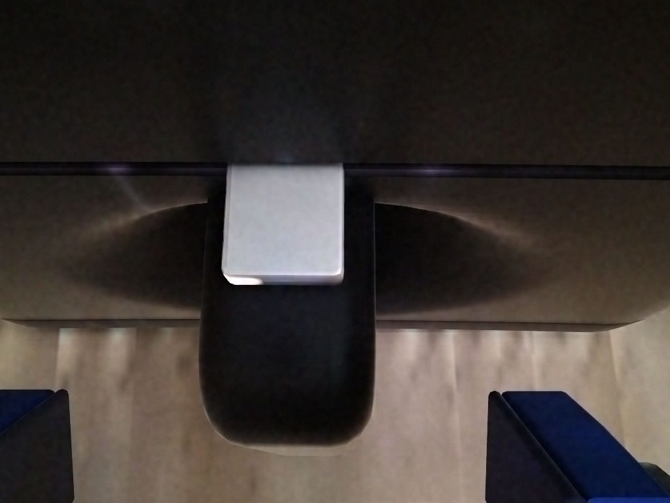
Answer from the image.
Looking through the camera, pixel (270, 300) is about 11.3 centimetres away.
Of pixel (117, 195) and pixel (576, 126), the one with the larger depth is pixel (117, 195).
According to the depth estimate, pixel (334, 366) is 11.1 centimetres from the camera.
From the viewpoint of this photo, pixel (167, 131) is 9.9 centimetres away.
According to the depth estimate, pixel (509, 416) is 8.9 centimetres from the camera.
